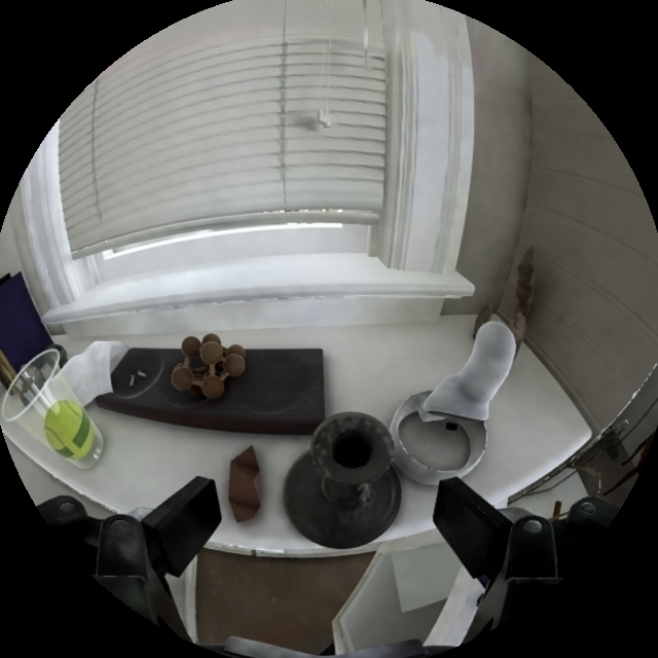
Operator question: how far should I jog the arm left/right and up/down to center on the white hand controller at column 464, row 391? -> I'd say 107mm right and 29mm up.
How much lateral travel brings the tool tip in line with the candlestick at column 339, row 467? -> About 6mm right, I think.
Is the brown wooden ball ornament at column 210, row 384 at a distance of less than 300mm from the tips of the gripper fingers? (yes/no) -> Yes
What depth does the camera see the tall rock at column 523, row 303 at? -> I'd say 272mm.
Measure the sideways offset of pixel column 287, row 338 from the jaws. -> My estimate is 57mm left.
Along the gripper's forward direction, how far do the fingertips have left to the white hand controller at column 464, row 391? -> I'd say 77mm.
how far in front of the tool tip is the clear plastic cup at column 81, row 429, along the approach -> About 47mm, forward only.
Still short of the candlestick at column 339, row 467 after the jaws advance 40mm straight ahead? (yes/no) -> No
